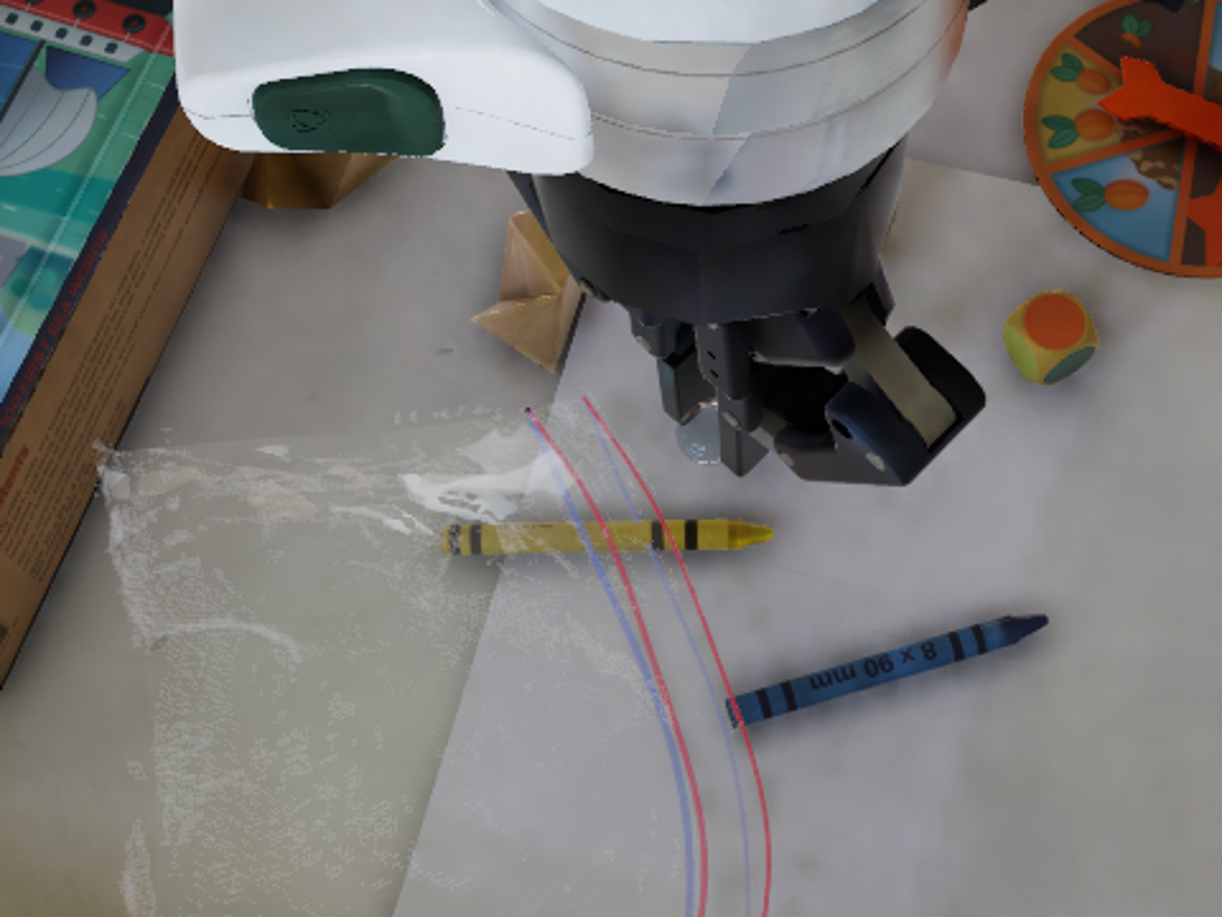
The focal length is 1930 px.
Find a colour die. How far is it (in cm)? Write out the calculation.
Location: (1032, 332)
Edges: (1013, 361), (1086, 312)
Size in pixels = √((1086 − 1013)² + (361 − 312)²) = 88 px
Actual size ≈ 2.5 cm
Depth = focal length × actual size ÷ size in pixels = 1930 × 2.5 ÷ 88 = 54.8 cm
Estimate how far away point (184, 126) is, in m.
0.504
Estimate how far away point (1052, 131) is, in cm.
55.6
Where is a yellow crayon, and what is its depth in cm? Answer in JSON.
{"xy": [696, 533], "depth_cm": 50.1}
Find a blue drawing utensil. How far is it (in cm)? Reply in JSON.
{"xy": [978, 635], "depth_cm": 49.2}
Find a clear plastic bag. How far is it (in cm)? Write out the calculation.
Location: (395, 589)
Edges: (145, 687), (717, 653)
Size in pixels = √((717 − 145)² + (687 − 653)²) = 573 px
Actual size ≈ 13.1 cm
Depth = focal length × actual size ÷ size in pixels = 1930 × 13.1 ÷ 573 = 44.1 cm
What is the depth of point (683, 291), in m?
0.359
